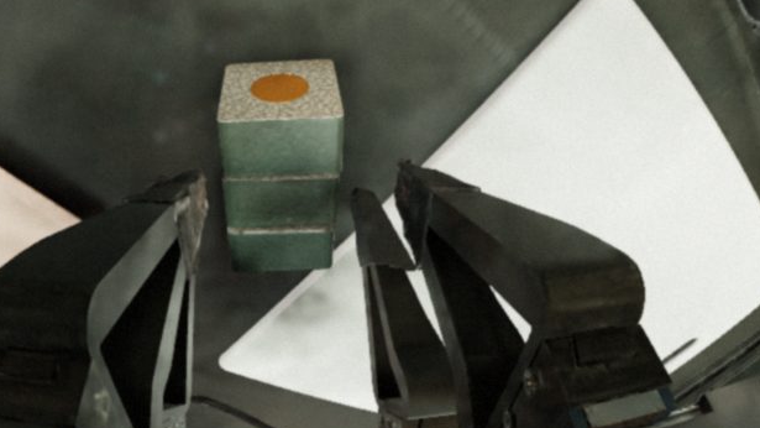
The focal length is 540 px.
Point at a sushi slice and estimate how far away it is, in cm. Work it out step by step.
Position in the image: (277, 192)
Edge pixels: (223, 197), (337, 204)
Size in pixels = sqrt((337 - 223)^2 + (204 - 197)^2) = 114 px
Physical size: about 3.7 cm
Depth = focal length * physical size / size in pixels = 540 * 3.7 / 114 = 17.5 cm
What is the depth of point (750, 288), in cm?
30.5
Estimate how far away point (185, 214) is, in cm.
12.1
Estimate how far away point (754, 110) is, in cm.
20.6
